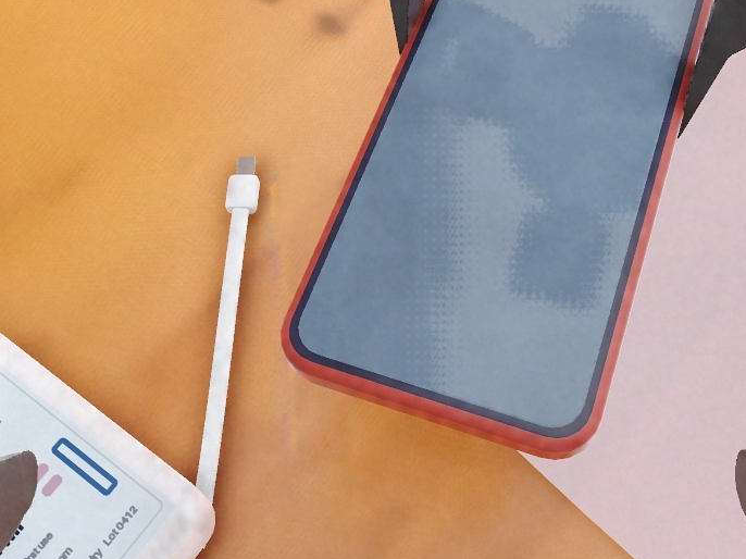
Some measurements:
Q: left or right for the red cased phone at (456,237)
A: right
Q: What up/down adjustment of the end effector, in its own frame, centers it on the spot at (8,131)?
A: up 4.1 centimetres
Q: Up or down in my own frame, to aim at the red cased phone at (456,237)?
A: up
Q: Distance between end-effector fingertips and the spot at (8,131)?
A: about 26.1 centimetres
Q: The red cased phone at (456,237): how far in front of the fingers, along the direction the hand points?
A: about 8.9 centimetres
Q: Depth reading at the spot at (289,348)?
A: about 22.5 centimetres
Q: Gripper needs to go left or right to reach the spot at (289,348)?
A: left
